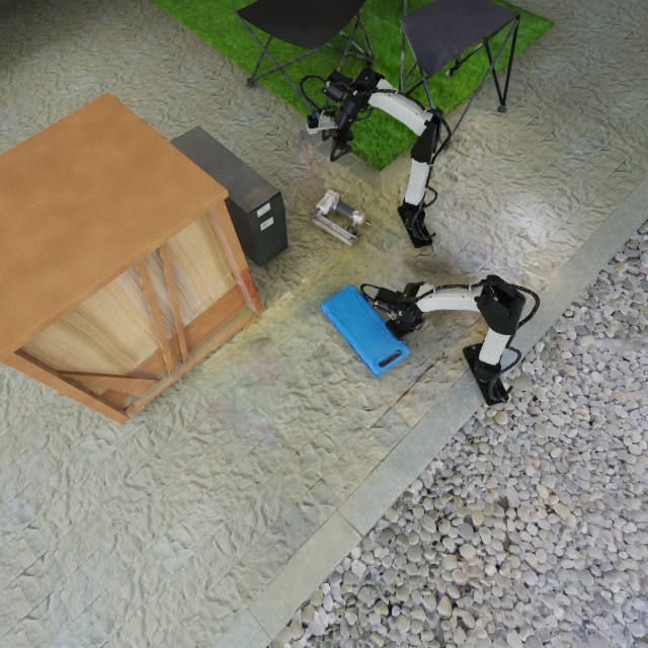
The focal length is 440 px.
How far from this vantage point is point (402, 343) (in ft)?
4.606

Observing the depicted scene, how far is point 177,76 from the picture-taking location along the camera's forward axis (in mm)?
2155

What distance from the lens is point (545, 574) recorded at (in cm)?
124.7

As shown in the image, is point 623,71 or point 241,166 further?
point 623,71

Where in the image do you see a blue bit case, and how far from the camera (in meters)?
(368, 336), 1.419 meters

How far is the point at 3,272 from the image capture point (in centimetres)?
89.6

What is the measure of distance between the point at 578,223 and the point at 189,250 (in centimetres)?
141.0

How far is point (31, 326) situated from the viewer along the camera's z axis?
83.5cm

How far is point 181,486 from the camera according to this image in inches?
50.77

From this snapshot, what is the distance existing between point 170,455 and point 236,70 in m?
1.839

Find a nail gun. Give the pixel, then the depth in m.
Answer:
(332, 201), 1.694 m

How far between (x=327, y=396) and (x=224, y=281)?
477 mm

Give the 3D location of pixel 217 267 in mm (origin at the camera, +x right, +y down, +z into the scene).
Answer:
(-299, -157, 1227)

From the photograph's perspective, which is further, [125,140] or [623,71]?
[623,71]

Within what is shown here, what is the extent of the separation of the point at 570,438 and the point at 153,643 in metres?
1.331

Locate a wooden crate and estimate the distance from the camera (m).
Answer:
(90,195), 0.979 m

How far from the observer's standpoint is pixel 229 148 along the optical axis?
1.912 m

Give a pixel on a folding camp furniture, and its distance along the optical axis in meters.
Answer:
(437, 39), 1.592 meters

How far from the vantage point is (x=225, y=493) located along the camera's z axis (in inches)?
50.17

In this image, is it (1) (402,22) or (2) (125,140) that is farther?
(1) (402,22)

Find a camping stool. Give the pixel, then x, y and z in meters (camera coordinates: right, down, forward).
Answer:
(311,14), at (-0.053, -1.306, 1.848)

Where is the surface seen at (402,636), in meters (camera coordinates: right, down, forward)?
(0.213, 0.849, 1.190)
